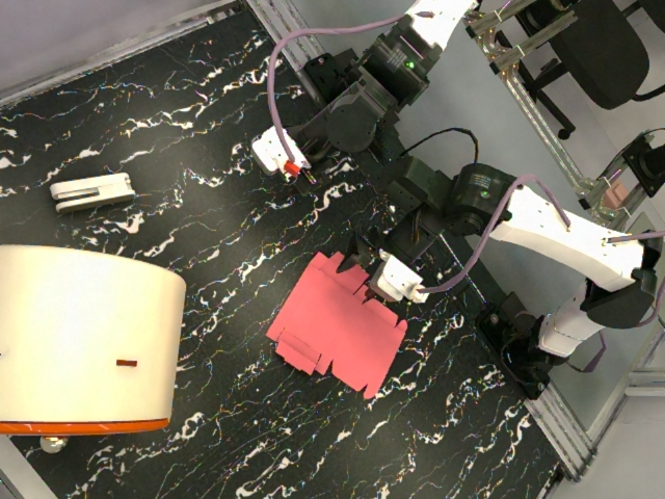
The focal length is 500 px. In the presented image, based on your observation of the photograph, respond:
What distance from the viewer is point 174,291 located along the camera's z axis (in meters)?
0.578

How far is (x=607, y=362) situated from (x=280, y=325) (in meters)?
0.807

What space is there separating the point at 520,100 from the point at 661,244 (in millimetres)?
739

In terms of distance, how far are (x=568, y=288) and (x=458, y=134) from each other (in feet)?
1.444

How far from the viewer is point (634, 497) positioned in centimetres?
93.3

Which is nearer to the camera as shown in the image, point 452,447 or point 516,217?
point 516,217

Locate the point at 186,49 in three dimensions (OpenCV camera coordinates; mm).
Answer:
(-257, -352, 880)

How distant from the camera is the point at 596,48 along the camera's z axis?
194.9 cm

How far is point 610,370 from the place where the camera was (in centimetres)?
115.8

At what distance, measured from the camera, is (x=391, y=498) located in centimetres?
85.2

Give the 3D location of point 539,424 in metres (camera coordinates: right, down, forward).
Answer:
(0.429, 0.362, 1.034)

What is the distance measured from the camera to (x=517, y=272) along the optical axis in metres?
1.102

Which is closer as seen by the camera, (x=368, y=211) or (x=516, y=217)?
(x=516, y=217)

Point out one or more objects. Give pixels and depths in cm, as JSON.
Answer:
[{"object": "unfolded paper box", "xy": [321, 324], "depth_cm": 86.7}]

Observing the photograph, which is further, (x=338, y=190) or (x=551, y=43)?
(x=551, y=43)

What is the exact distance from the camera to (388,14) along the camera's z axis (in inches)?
43.83

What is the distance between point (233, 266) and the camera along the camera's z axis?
826mm

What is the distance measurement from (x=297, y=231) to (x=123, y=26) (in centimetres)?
46.1
